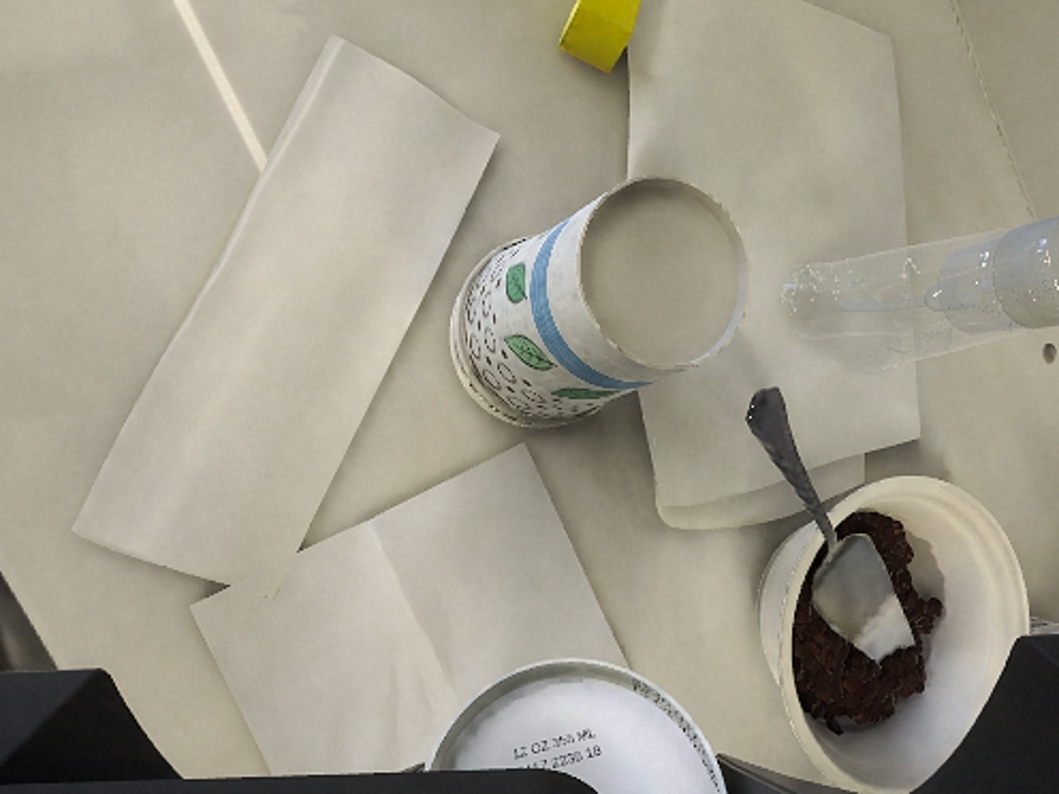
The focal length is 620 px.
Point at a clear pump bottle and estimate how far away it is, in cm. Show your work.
Pixel: (863, 302)
Edge pixels: (791, 326), (994, 289)
Apparent span = sqrt((994 - 791)**2 + (326 - 289)**2) = 206 px
Physical span ~ 10.4 cm
Distance = focal length * physical span / apparent span = 620 * 10.4 / 206 = 31.3 cm
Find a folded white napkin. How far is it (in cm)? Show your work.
Pixel: (257, 370)
Edge pixels: (171, 567), (415, 79)
Apparent span = sqrt((415 - 171)**2 + (567 - 79)**2) = 546 px
Physical span ~ 23.5 cm
Distance = focal length * physical span / apparent span = 620 * 23.5 / 546 = 26.7 cm
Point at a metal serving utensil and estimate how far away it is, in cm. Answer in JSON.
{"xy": [848, 568], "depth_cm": 31.1}
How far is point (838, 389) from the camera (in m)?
0.348
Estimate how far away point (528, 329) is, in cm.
21.5
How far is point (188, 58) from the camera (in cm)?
26.3
